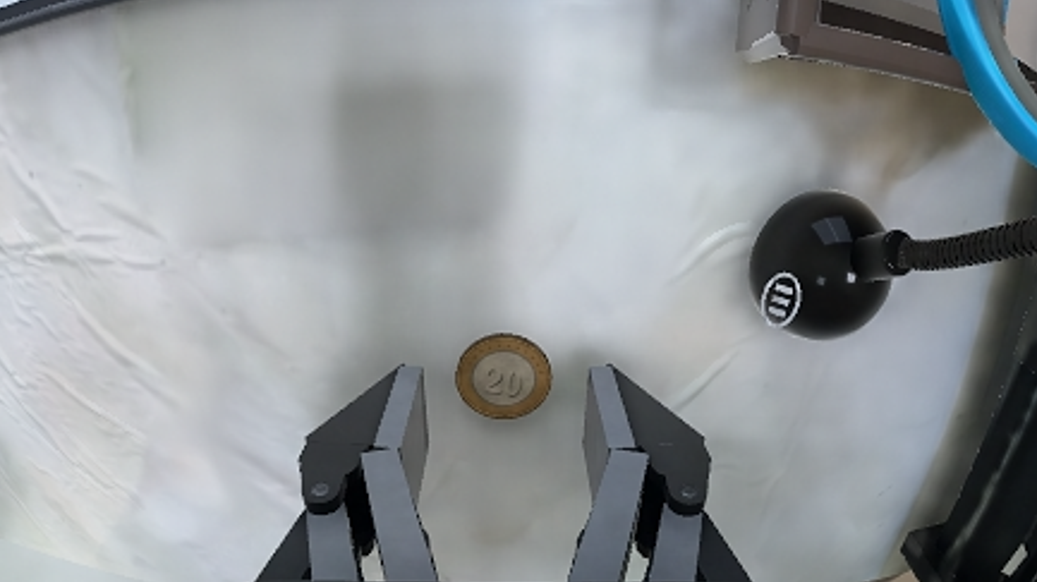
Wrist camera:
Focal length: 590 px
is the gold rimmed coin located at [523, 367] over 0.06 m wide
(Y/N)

N.

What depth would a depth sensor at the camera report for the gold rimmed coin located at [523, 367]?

0.177 m.

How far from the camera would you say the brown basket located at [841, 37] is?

0.078 m.

